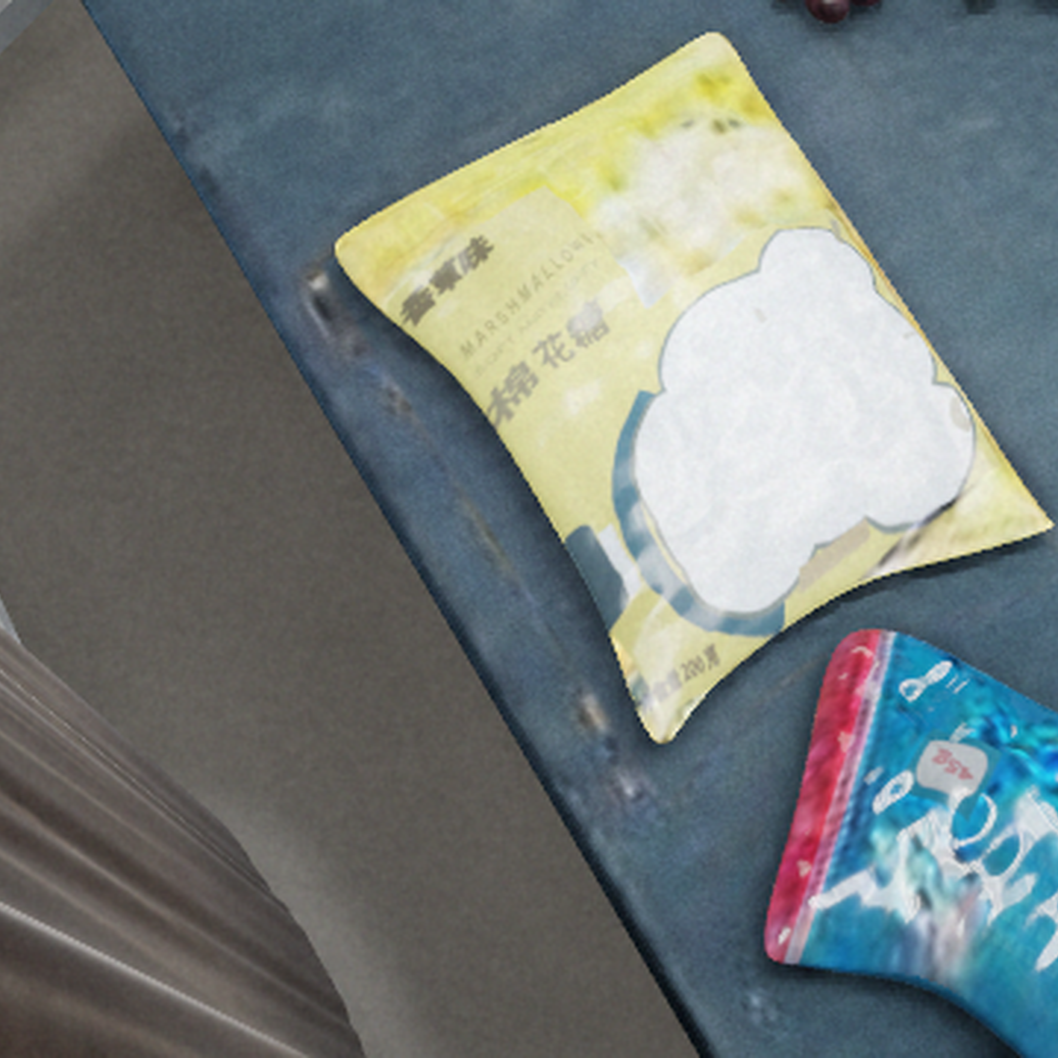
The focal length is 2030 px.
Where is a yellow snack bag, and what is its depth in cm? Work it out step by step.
Position in the image: (753, 421)
Edge pixels: (526, 135), (831, 599)
Size in the image = √((831 - 526)² + (599 - 135)²) = 555 px
True size ≈ 22.3 cm
Depth = focal length · true size / size in the image = 2030 · 22.3 / 555 = 81.6 cm
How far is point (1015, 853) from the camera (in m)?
0.70
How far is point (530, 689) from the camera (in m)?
0.76
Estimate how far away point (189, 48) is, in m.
0.87
